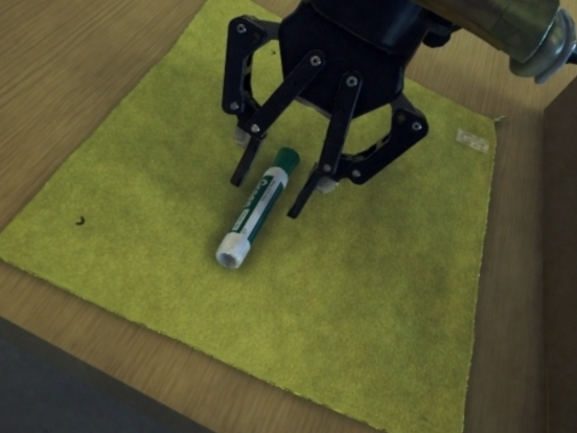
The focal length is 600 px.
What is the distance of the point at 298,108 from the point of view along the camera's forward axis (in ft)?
1.71

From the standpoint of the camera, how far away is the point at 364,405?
1.244 ft

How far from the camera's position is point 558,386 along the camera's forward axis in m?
0.42

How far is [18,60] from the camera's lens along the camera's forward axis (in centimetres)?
44.5

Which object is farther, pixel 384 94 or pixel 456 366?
pixel 456 366

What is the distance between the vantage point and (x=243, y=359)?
1.206 feet

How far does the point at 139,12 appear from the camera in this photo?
52.5 centimetres

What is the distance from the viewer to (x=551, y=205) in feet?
1.81

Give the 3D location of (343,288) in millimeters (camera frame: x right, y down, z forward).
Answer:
(39, 51, 426)

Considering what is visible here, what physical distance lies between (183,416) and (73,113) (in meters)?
0.23

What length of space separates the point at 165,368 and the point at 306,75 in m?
0.19

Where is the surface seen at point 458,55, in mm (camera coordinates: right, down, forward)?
(192, -181, 678)

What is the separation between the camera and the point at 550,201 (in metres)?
0.56

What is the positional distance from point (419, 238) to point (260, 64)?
8.23 inches

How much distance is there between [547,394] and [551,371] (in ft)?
0.06

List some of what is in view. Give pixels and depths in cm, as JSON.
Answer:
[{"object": "marker", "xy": [267, 198], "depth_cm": 42.5}]

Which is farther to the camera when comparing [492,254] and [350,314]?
[492,254]

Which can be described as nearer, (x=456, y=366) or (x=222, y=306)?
(x=222, y=306)
